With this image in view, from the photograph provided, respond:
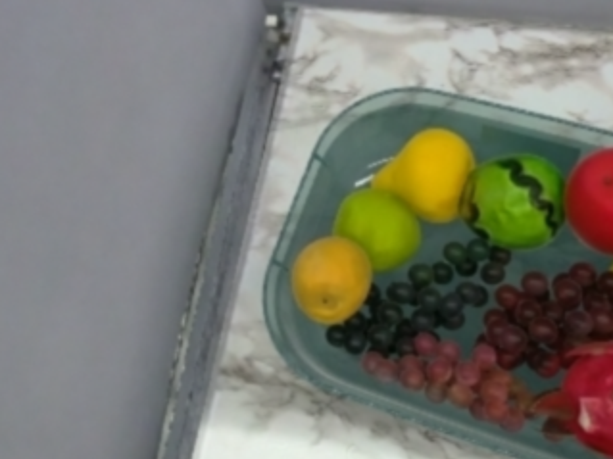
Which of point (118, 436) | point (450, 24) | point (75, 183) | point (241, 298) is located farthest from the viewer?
point (450, 24)

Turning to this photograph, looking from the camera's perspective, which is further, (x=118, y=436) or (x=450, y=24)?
(x=450, y=24)

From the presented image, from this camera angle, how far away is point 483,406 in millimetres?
626

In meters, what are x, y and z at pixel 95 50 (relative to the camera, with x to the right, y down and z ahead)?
(-0.136, -0.114, 0.551)

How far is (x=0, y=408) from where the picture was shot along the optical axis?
19.32 inches

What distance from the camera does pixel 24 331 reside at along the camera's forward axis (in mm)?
506

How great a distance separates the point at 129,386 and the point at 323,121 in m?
0.29

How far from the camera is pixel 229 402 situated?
0.72 metres

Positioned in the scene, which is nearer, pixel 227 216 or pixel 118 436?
pixel 118 436

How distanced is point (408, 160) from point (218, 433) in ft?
0.88

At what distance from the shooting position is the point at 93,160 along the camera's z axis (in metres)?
0.57

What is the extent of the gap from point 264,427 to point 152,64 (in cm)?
30.0

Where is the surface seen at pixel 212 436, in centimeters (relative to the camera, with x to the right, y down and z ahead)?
(-7.7, 16.8, 70.8)

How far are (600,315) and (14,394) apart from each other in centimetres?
40.2

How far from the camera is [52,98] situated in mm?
507

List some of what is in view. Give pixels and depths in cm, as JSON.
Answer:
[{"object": "yellow-orange fruit", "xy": [331, 296], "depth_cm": 64.3}, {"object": "dark red grapes", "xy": [604, 325], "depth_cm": 63.0}, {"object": "yellow pear", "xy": [439, 150], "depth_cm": 67.7}, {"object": "pink grapes", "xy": [444, 383], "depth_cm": 63.7}, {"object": "black grapes", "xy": [471, 294], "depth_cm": 66.2}]

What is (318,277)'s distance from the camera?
641 millimetres

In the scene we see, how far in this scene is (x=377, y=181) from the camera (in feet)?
2.33
